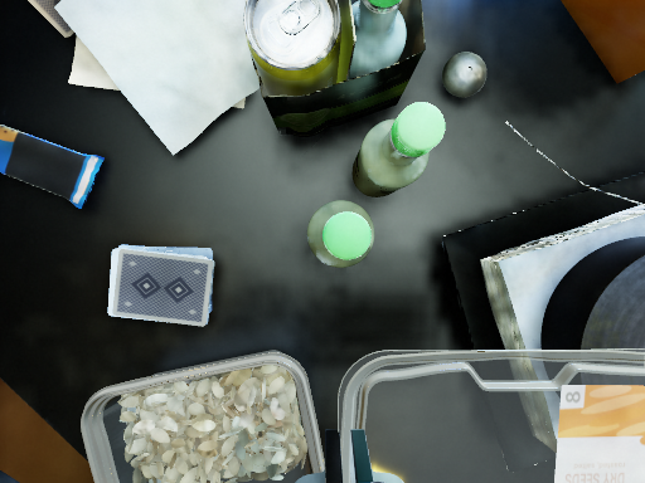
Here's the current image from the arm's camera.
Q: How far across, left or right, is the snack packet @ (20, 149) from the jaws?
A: Should be 28.9 cm to the left.
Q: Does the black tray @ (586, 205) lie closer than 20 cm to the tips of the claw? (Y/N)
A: N
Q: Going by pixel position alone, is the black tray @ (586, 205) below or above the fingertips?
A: In the camera image, the black tray @ (586, 205) is above the fingertips.
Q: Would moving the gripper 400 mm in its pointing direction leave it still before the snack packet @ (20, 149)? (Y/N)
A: N
